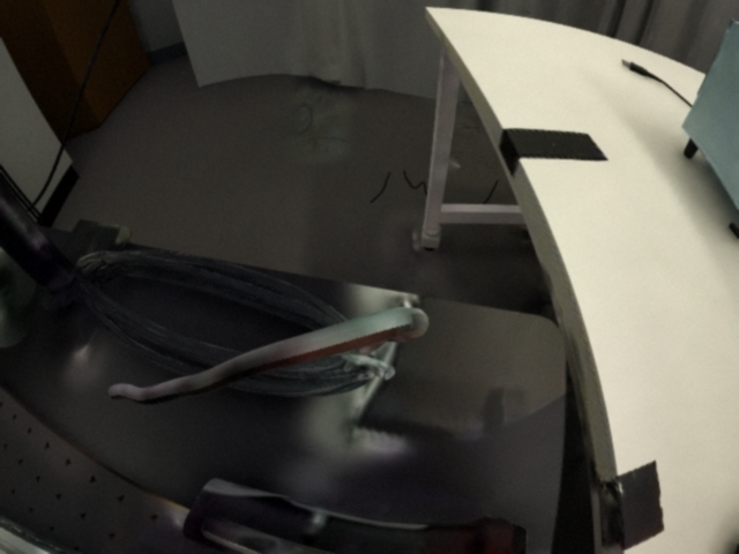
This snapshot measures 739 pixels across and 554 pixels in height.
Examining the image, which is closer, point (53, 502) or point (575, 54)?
point (53, 502)

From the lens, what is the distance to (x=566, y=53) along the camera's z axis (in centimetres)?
47.3

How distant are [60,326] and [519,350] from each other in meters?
0.34

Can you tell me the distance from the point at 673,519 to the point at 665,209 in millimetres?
283

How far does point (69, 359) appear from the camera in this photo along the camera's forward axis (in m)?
0.19

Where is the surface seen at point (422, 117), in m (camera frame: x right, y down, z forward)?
(0.270, -0.823, 1.675)

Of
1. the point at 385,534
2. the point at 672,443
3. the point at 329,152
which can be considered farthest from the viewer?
the point at 329,152

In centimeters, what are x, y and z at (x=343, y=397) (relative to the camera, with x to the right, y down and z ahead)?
(-1.4, 6.6, 18.6)

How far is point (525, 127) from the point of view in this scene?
32.7 cm

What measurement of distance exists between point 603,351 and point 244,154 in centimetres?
168.3

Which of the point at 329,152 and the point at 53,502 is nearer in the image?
the point at 53,502

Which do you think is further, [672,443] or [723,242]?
[723,242]

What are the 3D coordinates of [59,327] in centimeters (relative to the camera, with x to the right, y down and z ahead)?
(-25.3, 4.1, 20.7)

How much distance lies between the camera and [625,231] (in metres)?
0.25

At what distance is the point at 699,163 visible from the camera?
31.4 centimetres

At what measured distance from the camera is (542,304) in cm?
108.2

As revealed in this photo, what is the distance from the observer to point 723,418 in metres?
0.15

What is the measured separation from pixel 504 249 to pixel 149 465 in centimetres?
123.1

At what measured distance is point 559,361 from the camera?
0.633 ft

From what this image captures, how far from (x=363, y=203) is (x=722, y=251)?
1199 millimetres

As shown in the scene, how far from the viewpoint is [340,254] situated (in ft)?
3.97

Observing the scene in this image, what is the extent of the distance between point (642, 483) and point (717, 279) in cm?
21.6

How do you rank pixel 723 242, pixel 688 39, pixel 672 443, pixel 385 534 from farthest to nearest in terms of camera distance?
1. pixel 688 39
2. pixel 723 242
3. pixel 672 443
4. pixel 385 534
